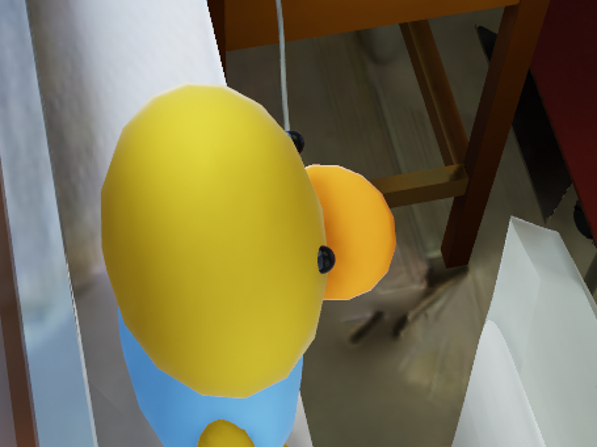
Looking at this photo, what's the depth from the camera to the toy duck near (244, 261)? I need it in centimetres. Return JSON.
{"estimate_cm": 44.4}
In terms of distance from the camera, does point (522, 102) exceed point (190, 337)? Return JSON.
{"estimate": true}
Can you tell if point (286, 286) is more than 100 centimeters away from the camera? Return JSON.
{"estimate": false}
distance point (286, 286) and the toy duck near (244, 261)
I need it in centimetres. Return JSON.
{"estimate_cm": 1.9}
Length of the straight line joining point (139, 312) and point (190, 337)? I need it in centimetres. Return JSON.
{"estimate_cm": 2.4}
